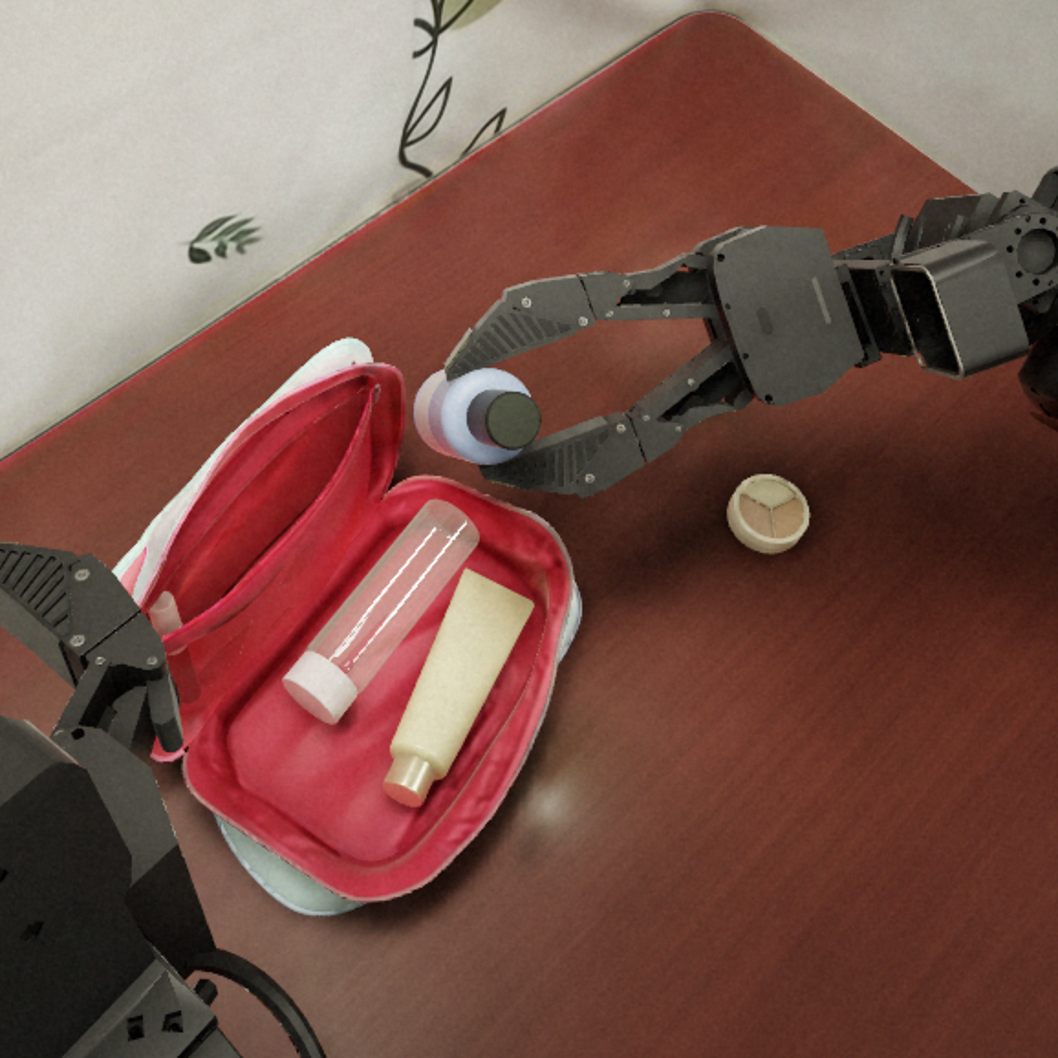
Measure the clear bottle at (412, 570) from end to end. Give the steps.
Actual size ≈ 10.8 cm
Opposite edges: (337, 666), (460, 510)
Size in pixels = sqrt((460 - 337)^2 + (666 - 510)^2) = 199 px
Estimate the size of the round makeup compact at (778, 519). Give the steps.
Actual size ≈ 4.5 cm
Opposite edges: (732, 496), (804, 532)
Size in pixels = sqrt((804 - 732)^2 + (532 - 496)^2) = 80 px
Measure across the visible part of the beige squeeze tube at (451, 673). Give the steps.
Actual size ≈ 3.6 cm
Opposite edges: (426, 661), (488, 692)
Size in pixels = sqrt((488 - 426)^2 + (692 - 661)^2) = 69 px
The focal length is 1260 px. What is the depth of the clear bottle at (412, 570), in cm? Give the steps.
Depth = focal length * actual size / size in pixels = 1260 * 10.8 / 199 = 68.4 cm
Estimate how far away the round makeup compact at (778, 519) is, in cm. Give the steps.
Depth = focal length * actual size / size in pixels = 1260 * 4.5 / 80 = 70.9 cm
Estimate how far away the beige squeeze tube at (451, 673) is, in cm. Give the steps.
Depth = focal length * actual size / size in pixels = 1260 * 3.6 / 69 = 65.7 cm
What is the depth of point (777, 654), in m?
0.699
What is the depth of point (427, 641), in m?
0.683
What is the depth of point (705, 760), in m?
0.663
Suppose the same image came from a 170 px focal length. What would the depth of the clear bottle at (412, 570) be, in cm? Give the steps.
Depth = focal length * actual size / size in pixels = 170 * 10.8 / 199 = 9.2 cm
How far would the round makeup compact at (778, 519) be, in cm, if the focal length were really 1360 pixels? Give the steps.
Depth = focal length * actual size / size in pixels = 1360 * 4.5 / 80 = 76.5 cm
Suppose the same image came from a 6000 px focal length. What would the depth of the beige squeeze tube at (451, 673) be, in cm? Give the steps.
Depth = focal length * actual size / size in pixels = 6000 * 3.6 / 69 = 313.0 cm
